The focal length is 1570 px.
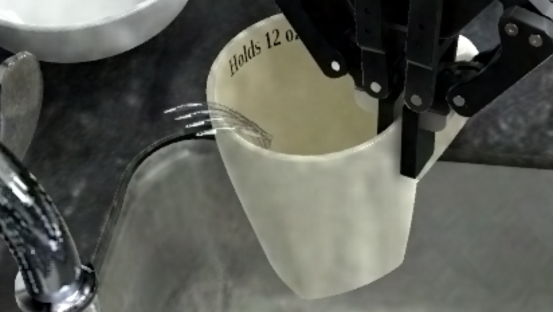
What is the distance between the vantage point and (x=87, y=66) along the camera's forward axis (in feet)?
2.764

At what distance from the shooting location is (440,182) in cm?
79.9

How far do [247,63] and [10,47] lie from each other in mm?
164

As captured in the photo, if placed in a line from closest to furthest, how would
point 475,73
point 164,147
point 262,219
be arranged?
point 475,73 → point 262,219 → point 164,147

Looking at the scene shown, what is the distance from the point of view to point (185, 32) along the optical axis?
0.855 meters

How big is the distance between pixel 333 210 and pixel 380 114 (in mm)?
47

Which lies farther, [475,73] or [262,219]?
[262,219]

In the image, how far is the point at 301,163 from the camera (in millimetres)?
641

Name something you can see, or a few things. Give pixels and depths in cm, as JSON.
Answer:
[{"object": "clear plastic fork", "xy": [208, 109], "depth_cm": 62.6}]

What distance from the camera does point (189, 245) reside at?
2.781 feet

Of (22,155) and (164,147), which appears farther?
(164,147)

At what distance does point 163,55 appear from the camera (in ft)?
2.767

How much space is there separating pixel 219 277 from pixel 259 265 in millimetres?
24

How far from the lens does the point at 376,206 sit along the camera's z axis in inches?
26.54

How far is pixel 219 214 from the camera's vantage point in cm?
84.2

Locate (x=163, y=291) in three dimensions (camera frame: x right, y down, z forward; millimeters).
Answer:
(-61, 73, 847)

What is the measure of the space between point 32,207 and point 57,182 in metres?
0.359

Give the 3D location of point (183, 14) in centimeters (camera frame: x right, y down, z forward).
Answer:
(-5.1, -7.8, 86.6)
